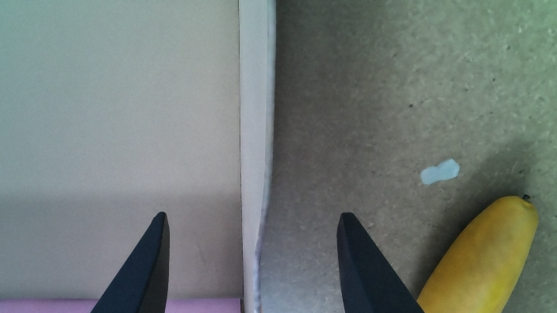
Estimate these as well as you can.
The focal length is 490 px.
Along the approach direction, how far must the gripper still advance to reach the yellow banana?
A) 16.9 inches
B) 1.9 inches
C) 4.0 inches
D) 8.2 inches

B

Tell me how much farther the gripper must advance to line up with the point at column 101, row 0.
A) 3.8 inches
B) 2.4 inches

A

Sideways, where's the yellow banana compared to the fingertips?
A) right 4.1 inches
B) left 4.1 inches

A

